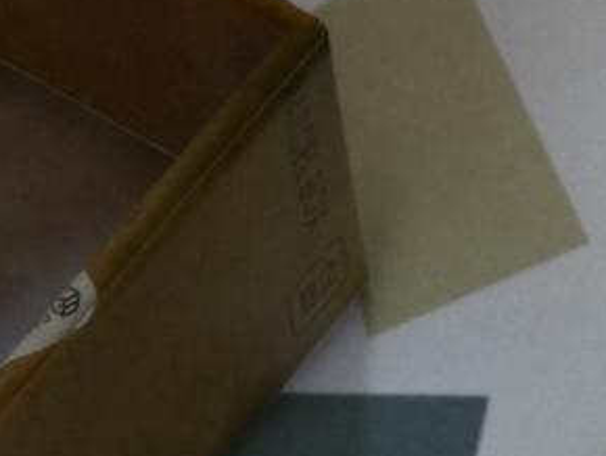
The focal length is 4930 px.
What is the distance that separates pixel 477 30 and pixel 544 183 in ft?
0.14

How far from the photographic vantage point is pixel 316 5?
106.1 centimetres

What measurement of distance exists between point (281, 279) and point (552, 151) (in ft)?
0.27

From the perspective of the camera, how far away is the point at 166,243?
3.040ft

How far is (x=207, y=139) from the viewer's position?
3.037ft

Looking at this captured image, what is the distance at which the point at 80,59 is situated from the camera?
100.7 centimetres

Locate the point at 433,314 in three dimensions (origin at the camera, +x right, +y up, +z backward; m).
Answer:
(0.027, -0.018, -1.018)

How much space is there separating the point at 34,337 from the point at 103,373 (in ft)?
0.09

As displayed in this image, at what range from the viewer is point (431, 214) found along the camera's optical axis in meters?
1.03

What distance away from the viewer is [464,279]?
1022mm

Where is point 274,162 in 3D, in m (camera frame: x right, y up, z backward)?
(-0.005, 0.013, -0.949)

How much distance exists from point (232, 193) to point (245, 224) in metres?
0.01

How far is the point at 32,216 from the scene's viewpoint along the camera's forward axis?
40.41 inches

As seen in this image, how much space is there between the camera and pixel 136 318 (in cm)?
93.3

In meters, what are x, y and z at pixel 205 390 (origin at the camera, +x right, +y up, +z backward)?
(-0.019, -0.032, -0.977)

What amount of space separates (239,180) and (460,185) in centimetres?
10.4

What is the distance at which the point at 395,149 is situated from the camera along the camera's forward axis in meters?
1.04

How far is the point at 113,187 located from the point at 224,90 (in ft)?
0.20
